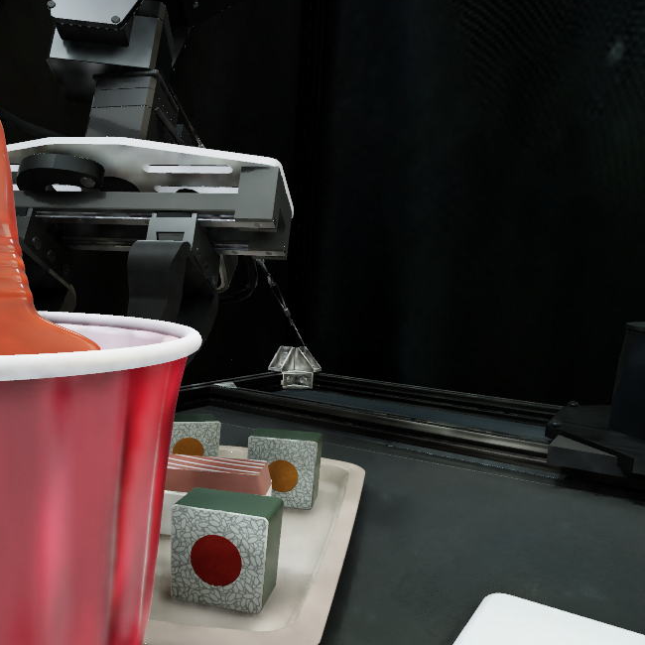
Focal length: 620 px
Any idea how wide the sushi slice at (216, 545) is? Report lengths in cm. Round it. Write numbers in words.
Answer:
four centimetres
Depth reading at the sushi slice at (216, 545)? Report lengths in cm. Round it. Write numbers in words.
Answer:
twenty-two centimetres
